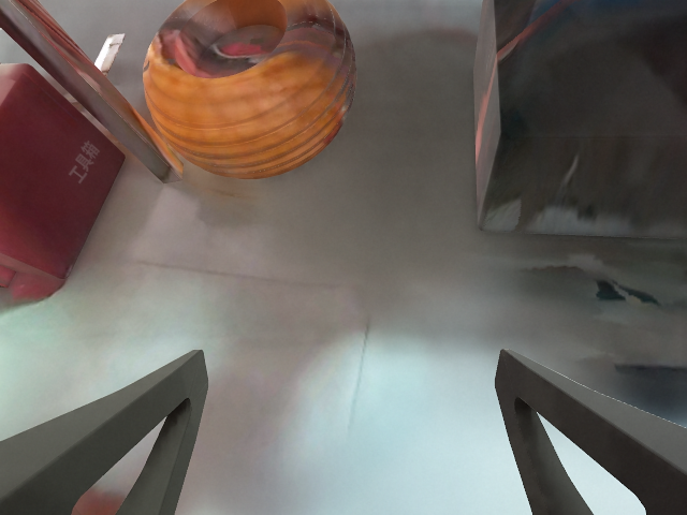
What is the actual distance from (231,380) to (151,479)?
500 mm

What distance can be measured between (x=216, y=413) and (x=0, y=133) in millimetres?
466

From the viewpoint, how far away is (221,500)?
523mm

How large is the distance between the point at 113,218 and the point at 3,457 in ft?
2.46

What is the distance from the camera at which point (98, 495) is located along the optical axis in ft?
1.81

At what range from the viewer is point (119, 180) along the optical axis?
757mm

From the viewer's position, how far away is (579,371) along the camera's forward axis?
507 millimetres

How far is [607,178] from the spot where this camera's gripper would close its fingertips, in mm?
429

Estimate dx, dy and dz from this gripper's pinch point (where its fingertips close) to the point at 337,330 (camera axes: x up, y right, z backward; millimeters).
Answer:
(-68, -11, -450)

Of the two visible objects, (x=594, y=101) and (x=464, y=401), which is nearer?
(x=594, y=101)

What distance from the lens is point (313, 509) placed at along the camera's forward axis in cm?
50.1

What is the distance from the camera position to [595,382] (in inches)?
19.67

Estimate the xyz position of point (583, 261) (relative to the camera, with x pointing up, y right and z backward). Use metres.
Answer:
(-0.005, 0.316, -0.556)

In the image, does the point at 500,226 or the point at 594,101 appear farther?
the point at 500,226

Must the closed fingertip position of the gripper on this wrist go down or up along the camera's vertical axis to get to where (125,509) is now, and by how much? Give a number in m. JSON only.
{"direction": "down", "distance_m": 0.026}

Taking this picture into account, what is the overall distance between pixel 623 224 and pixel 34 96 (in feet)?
2.64

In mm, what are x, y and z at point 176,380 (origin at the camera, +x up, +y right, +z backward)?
(-31, -42, -107)

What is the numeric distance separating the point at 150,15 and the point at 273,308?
75.7 centimetres

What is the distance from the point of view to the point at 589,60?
36.0cm

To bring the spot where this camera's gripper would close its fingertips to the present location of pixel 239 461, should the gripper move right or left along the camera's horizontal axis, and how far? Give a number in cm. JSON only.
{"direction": "left", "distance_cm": 13.4}

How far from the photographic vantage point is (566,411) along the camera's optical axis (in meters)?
0.09

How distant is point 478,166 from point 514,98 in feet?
0.65

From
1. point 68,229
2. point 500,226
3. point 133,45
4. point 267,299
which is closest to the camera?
point 500,226

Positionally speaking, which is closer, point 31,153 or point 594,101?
point 594,101

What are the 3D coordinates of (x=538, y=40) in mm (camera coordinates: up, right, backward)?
(201, 180, -390)

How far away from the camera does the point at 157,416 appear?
3.82 inches

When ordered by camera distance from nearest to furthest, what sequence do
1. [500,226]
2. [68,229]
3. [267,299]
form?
[500,226]
[267,299]
[68,229]
